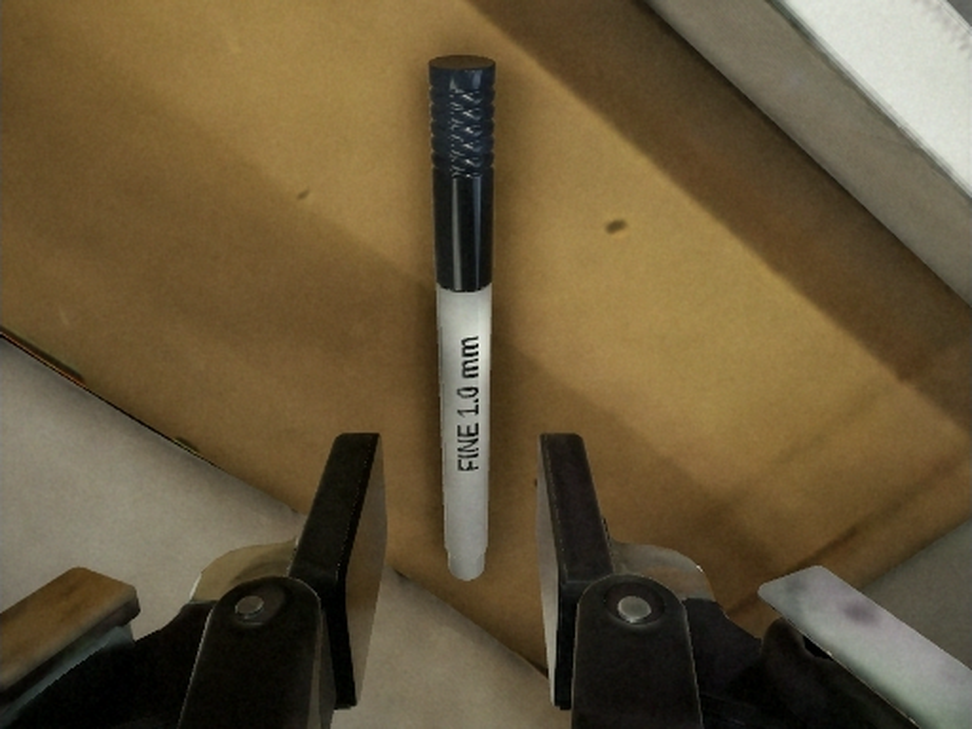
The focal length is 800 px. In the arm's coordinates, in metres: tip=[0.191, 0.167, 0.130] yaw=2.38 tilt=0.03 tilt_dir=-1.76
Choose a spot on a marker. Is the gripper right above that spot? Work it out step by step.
Marker: pixel (458, 477)
Going straight down, the gripper lands at: (470, 361)
Gap right in the image ~ -0.003 m
Gap up in the image ~ -0.033 m
Image right, in the arm's axes = (cos(yaw), sin(yaw)) = (cos(2.38), sin(2.38)) = (-0.724, 0.690)
Image up, in the arm's axes = (-sin(yaw), cos(yaw)) = (-0.690, -0.724)
Move = gap right * image right + gap up * image up = -0.003 * (-0.724, 0.690) + (-0.033) * (-0.690, -0.724) = (0.025, 0.022) m
Target = tip + move = (0.191, 0.167) + (0.025, 0.022) = (0.216, 0.189) m
Length of the move = sqrt(0.025**2 + 0.022**2) = 0.033 m
Lined up (within 0.02 m)? 0.033 >= 0.02, so no
